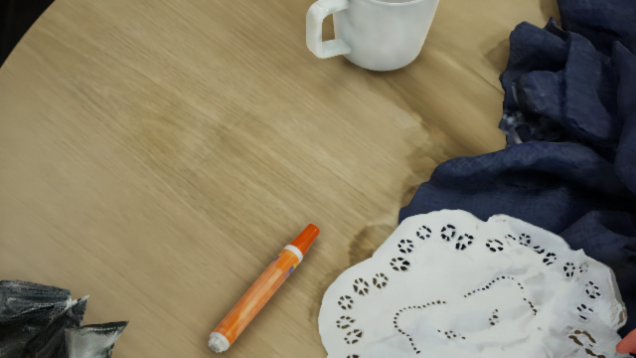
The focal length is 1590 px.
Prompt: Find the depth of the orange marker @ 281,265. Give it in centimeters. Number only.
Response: 117

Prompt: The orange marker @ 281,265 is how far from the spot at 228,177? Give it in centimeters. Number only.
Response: 11

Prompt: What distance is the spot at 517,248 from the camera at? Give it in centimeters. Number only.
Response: 119

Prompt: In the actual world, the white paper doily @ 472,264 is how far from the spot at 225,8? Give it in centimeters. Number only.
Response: 34

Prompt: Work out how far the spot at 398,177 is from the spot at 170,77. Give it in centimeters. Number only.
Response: 21

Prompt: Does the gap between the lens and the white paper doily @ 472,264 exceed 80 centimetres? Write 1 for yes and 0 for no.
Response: 1

